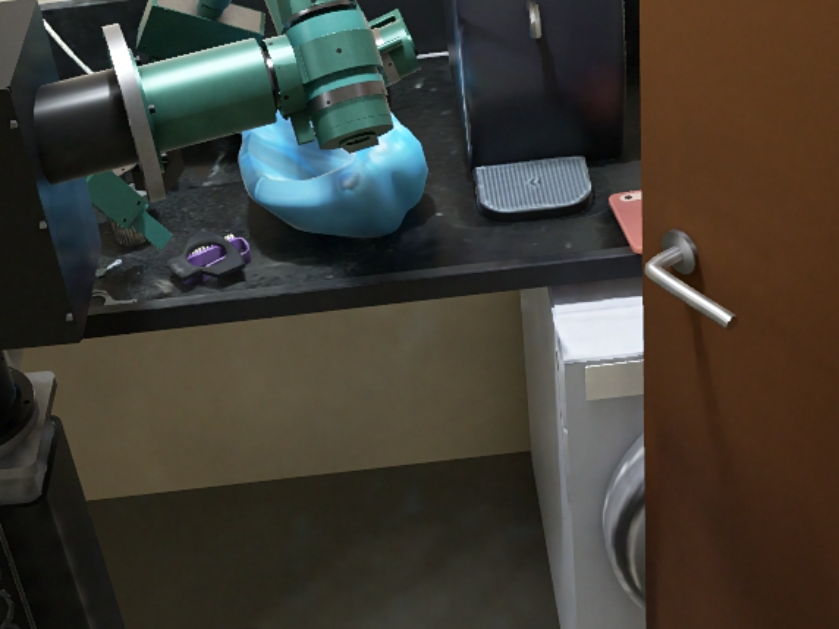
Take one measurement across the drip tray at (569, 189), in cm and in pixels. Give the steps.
True span ≈ 15.4 cm
Edges: (476, 197), (591, 183)
Span in the image = √((591 − 476)² + (197 − 183)²) = 116 px
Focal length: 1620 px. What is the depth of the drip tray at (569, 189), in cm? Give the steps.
Distance from the camera = focal length × true span ÷ span in the image = 1620 × 15.4 ÷ 116 = 215.1 cm
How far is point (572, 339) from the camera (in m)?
2.06
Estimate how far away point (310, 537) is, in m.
2.96
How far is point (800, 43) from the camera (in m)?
1.41
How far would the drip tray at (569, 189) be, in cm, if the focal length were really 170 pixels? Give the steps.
Distance from the camera = focal length × true span ÷ span in the image = 170 × 15.4 ÷ 116 = 22.6 cm
